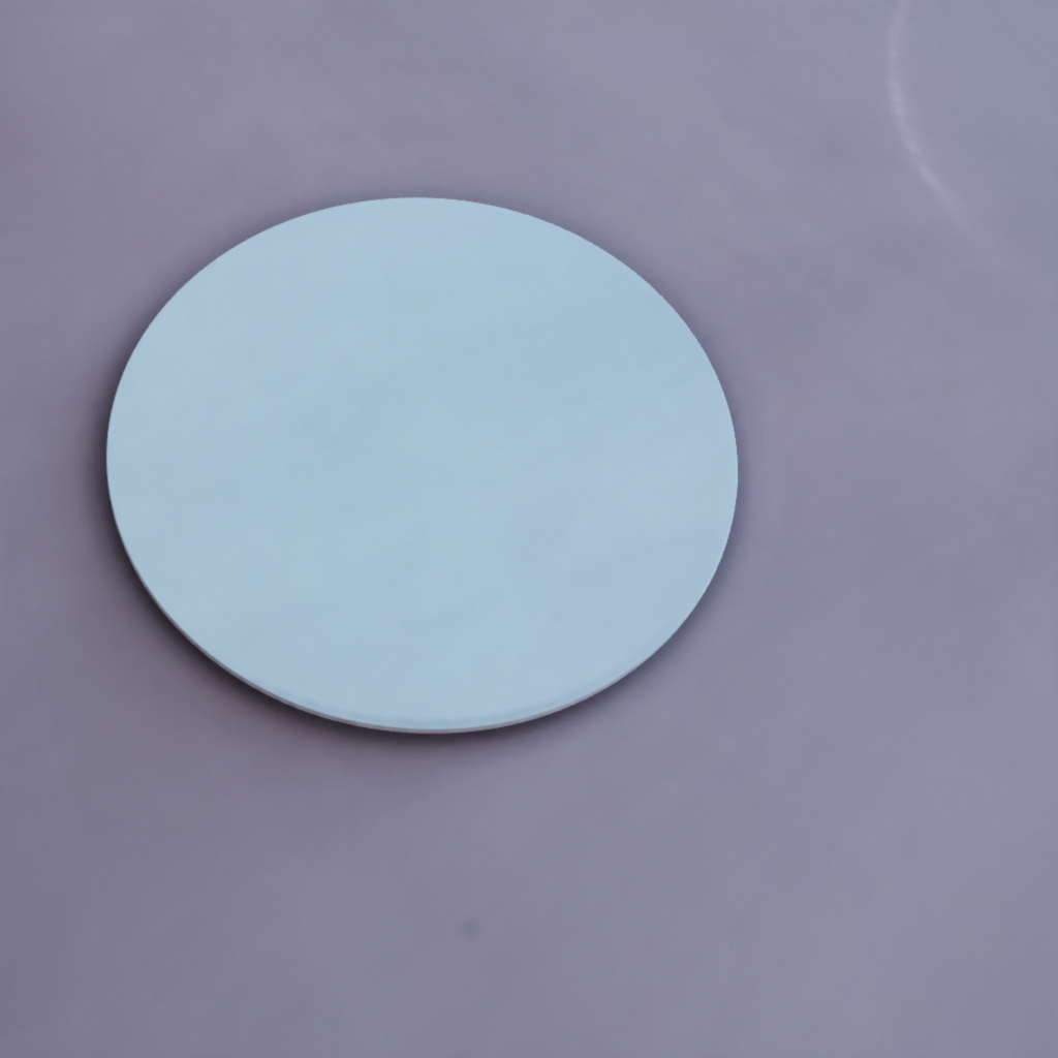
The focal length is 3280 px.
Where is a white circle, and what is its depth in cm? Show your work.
Pixel: (554, 427)
Edges: (106, 465), (737, 465)
Apparent size = 737 - 106 = 631 px
Real size: about 8.9 cm
Distance = focal length * real size / apparent size = 3280 * 8.9 / 631 = 46.3 cm
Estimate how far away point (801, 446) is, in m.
0.47
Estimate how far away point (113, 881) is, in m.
0.43
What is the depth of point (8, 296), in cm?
47.8
